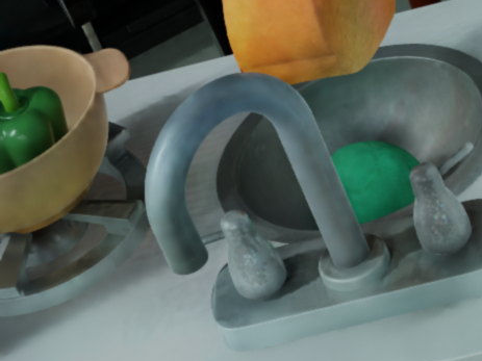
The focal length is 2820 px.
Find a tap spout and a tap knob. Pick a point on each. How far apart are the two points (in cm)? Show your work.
Tap spout: pixel (172, 216), depth: about 134.4 cm
Tap knob: pixel (257, 279), depth: about 143.4 cm
Offset in the image plane: about 5.3 cm
Depth offset = 143.4 - 134.4 = 9.0 cm
Total distance = sqrt(offset in the image plane^2 + depth offset^2) = sqrt(5.3^2 + 9.0^2) = 10.4 cm
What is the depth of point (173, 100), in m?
1.64
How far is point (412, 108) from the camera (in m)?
1.61
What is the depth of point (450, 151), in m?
1.60
